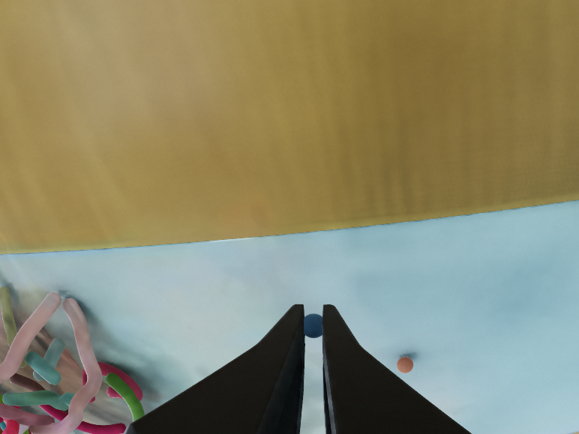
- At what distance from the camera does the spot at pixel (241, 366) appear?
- Approximately 0.09 metres.
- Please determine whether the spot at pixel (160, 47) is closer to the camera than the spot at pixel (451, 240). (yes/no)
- yes
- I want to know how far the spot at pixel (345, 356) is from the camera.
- About 0.09 metres from the camera.
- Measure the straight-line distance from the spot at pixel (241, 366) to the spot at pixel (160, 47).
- About 0.08 metres.
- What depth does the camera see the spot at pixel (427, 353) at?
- About 0.19 metres.
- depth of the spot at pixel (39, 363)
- That's 0.17 metres.
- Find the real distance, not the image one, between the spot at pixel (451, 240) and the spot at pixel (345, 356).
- About 0.07 metres.
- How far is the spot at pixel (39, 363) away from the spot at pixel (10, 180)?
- roughly 0.08 metres
